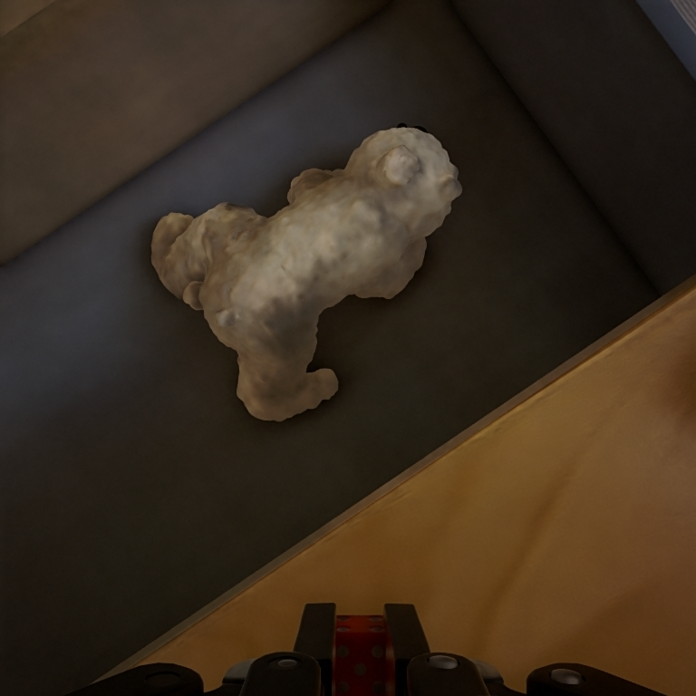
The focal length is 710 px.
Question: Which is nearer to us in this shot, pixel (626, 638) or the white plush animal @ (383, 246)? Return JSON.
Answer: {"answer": "pixel (626, 638)"}

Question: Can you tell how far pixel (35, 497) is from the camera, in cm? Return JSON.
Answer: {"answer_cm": 45.4}

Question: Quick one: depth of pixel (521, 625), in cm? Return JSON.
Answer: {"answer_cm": 21.7}

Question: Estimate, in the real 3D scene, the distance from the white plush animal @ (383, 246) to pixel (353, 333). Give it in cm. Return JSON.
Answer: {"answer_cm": 8.0}

